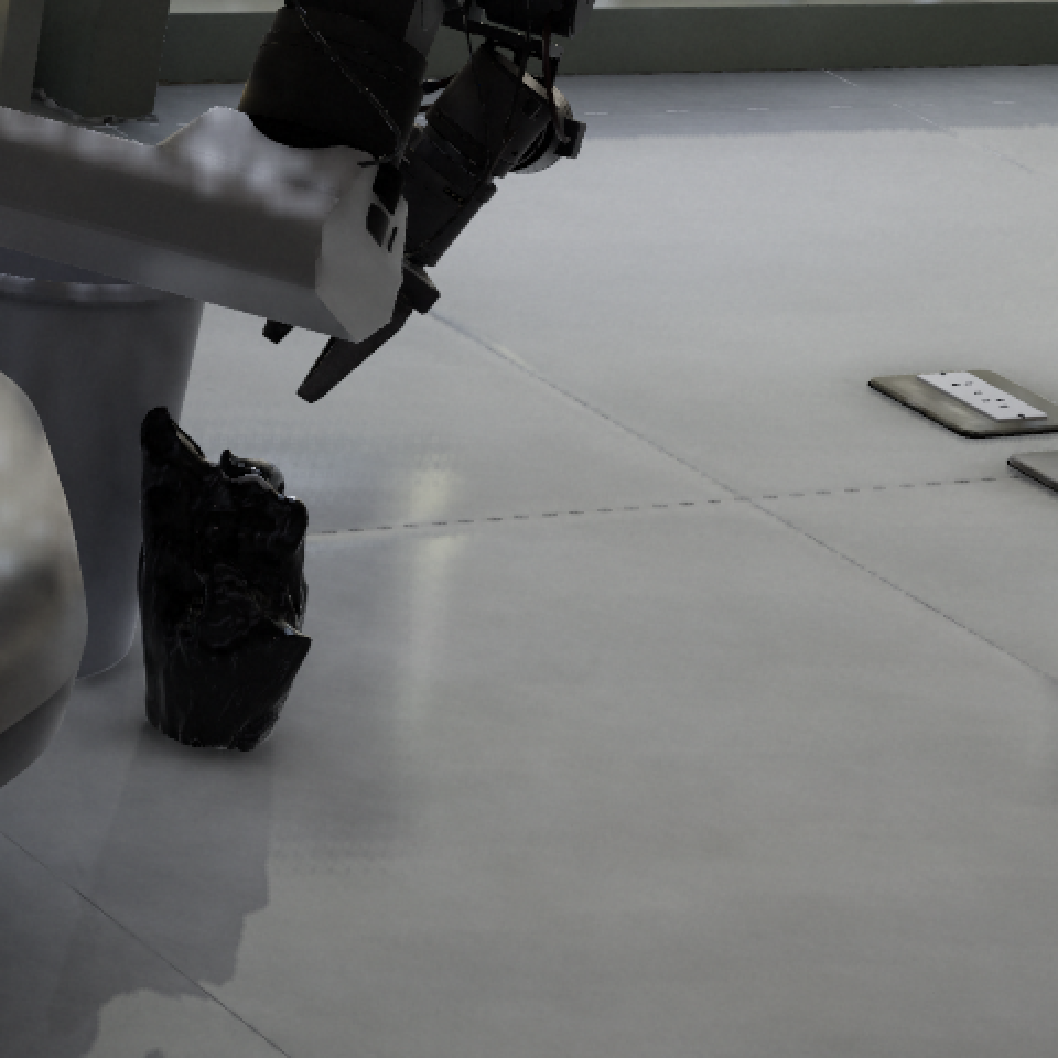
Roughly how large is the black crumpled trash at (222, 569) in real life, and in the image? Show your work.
Actual span ≈ 16.5 cm
Edges: (219, 460), (229, 748)
Span in pixels = √((229 - 219)² + (748 - 460)²) = 288 px
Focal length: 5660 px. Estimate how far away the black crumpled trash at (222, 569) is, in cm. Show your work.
Distance from the camera = focal length × actual span / span in pixels = 5660 × 16.5 / 288 = 324.3 cm
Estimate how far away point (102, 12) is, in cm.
431.9
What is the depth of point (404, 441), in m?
3.751
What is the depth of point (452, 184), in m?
3.086
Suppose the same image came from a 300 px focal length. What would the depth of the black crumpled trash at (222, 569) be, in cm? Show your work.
Distance from the camera = focal length × actual span / span in pixels = 300 × 16.5 / 288 = 17.2 cm
